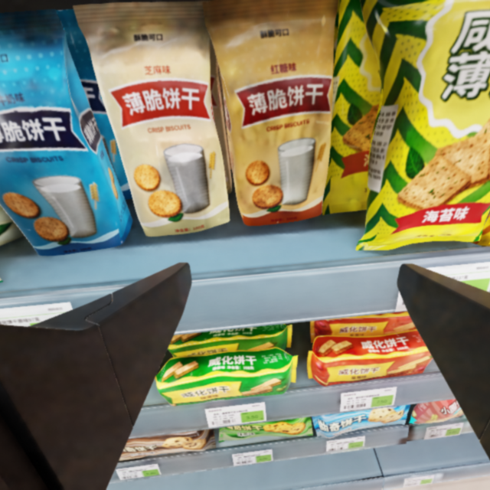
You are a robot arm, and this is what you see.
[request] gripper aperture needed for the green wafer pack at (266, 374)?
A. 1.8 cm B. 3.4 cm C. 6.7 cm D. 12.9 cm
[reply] C
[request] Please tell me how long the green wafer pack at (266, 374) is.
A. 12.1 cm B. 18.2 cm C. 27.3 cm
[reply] B
